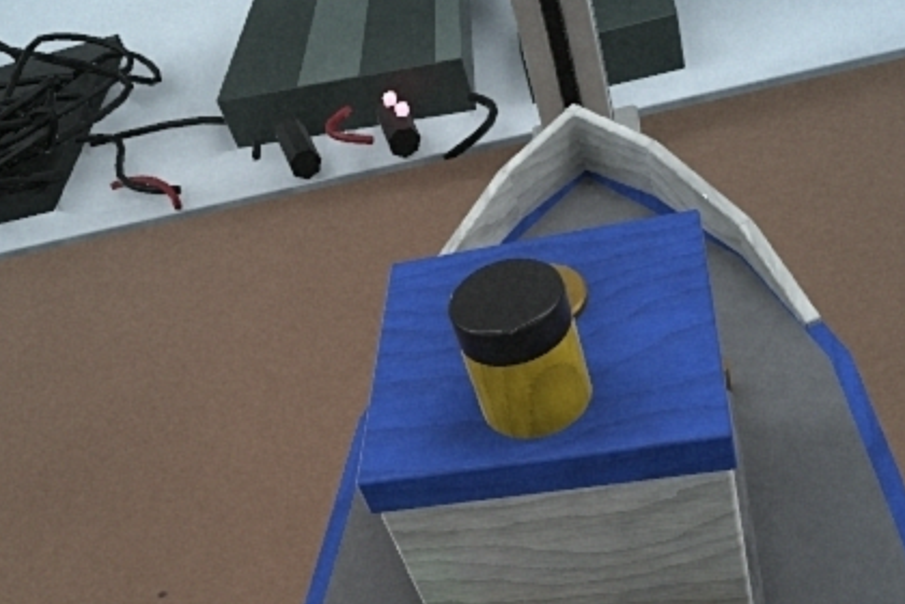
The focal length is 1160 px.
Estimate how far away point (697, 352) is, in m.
0.17
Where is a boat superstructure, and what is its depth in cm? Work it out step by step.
Location: (576, 382)
Edges: (359, 491), (738, 431)
Apparent span = sqrt((738 - 359)**2 + (491 - 431)**2) = 384 px
Actual span ~ 5.6 cm
Depth = focal length * actual span / apparent span = 1160 * 5.6 / 384 = 16.9 cm
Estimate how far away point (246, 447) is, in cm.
58.4
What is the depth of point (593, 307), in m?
0.19
